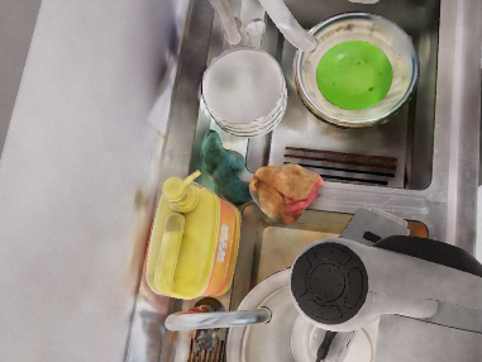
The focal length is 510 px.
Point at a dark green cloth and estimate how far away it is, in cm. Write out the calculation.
Location: (239, 195)
Edge pixels: (206, 140), (250, 199)
Apparent span = sqrt((250 - 206)^2 + (199 - 140)^2) = 74 px
Physical span ≈ 12.9 cm
Depth = focal length * physical span / apparent span = 510 * 12.9 / 74 = 88.9 cm
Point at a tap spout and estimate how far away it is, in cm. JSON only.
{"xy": [205, 308], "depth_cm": 79.7}
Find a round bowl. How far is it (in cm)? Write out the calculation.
Location: (394, 38)
Edge pixels: (296, 67), (417, 67)
Apparent span = 417 - 296 = 121 px
Physical span ≈ 23.2 cm
Depth = focal length * physical span / apparent span = 510 * 23.2 / 121 = 97.8 cm
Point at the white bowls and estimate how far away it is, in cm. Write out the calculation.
Location: (232, 80)
Edge pixels: (201, 86), (284, 86)
Apparent span = 284 - 201 = 83 px
Physical span ≈ 13.4 cm
Depth = focal length * physical span / apparent span = 510 * 13.4 / 83 = 82.3 cm
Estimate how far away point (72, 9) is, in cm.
50.5
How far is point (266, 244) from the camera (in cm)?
104.5
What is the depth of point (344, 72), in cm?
105.7
